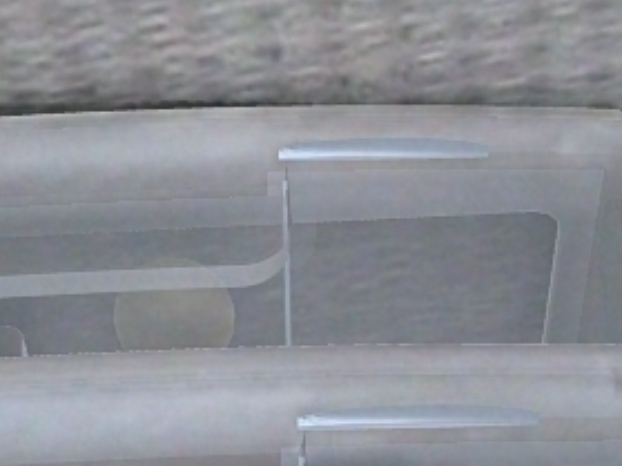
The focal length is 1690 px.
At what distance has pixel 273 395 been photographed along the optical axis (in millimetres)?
263

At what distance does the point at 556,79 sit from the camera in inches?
12.14

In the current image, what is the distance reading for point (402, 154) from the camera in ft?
1.009

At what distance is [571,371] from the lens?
265 mm

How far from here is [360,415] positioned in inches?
10.37

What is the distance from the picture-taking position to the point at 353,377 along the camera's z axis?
0.261 metres

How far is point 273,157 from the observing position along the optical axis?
0.311 meters
